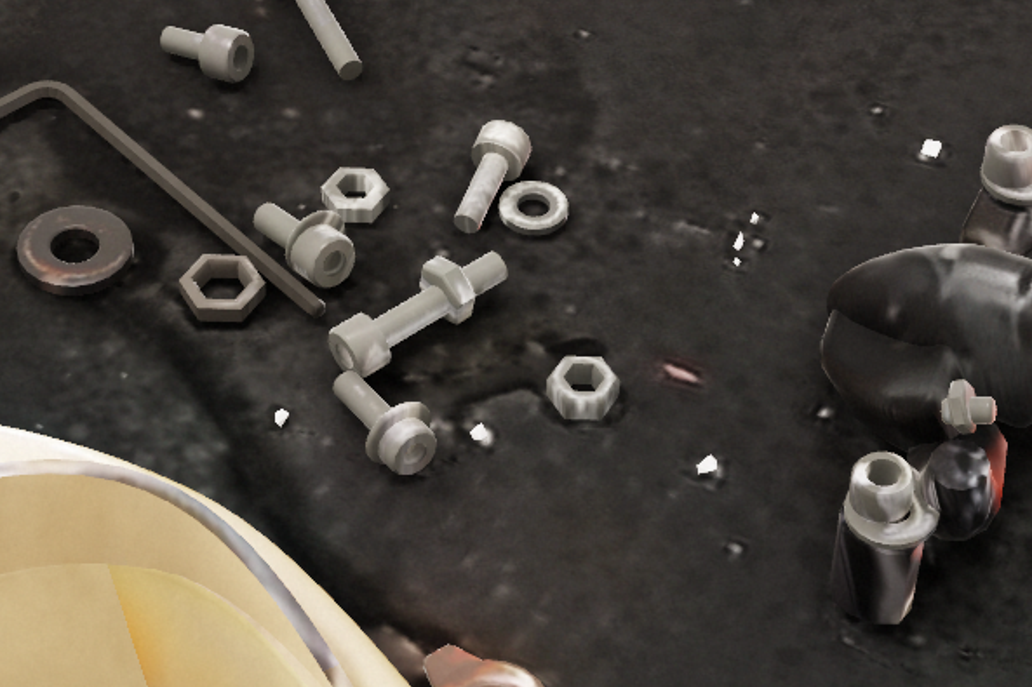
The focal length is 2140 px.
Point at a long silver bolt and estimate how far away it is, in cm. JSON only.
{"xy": [446, 291], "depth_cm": 35.9}
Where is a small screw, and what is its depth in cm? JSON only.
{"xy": [335, 258], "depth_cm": 36.8}
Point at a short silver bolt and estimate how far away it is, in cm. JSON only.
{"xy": [495, 162], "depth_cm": 38.1}
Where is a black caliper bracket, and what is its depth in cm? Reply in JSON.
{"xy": [987, 334], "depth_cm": 33.1}
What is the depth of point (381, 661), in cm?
26.5
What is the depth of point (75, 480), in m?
0.26
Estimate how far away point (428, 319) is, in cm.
35.9
